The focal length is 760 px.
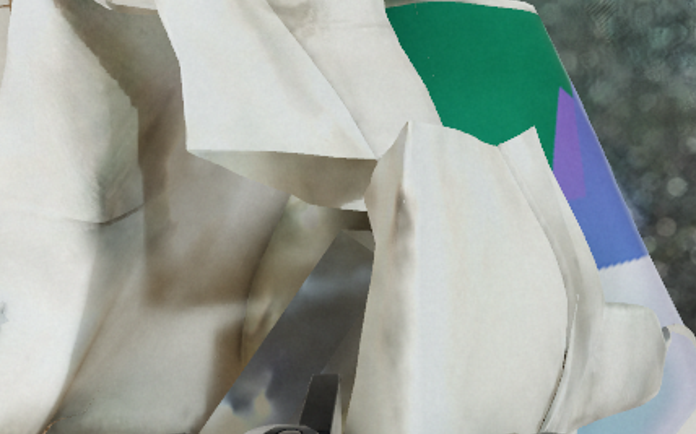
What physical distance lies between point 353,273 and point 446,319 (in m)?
0.252

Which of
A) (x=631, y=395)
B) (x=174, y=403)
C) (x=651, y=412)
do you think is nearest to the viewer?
(x=631, y=395)

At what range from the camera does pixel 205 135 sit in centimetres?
16.2

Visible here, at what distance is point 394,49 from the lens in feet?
0.712

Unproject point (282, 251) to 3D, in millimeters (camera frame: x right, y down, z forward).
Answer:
(-39, 20, 460)

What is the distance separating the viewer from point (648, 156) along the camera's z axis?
0.443 m

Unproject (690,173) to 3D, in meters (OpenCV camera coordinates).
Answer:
(0.202, -0.026, 0.437)

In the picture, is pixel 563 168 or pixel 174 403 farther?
pixel 174 403

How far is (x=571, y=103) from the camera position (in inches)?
12.06

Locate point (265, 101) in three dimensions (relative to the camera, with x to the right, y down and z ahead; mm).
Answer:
(-19, -27, 179)

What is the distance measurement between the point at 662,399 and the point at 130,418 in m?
0.274

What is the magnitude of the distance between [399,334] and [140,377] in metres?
0.323

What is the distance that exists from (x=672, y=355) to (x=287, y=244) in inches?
9.21

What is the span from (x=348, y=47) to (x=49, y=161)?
0.137 metres

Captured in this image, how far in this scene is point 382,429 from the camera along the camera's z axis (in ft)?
0.461

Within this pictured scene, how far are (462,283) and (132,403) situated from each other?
0.323m

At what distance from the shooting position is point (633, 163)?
44.5 cm

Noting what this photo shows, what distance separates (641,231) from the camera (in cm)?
44.4

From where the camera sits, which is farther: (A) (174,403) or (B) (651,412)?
(A) (174,403)

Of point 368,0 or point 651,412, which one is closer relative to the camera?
point 368,0

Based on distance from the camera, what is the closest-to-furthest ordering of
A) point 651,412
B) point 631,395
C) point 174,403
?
point 631,395
point 651,412
point 174,403

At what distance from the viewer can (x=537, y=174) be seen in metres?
0.190

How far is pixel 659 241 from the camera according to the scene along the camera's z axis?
1.448 ft
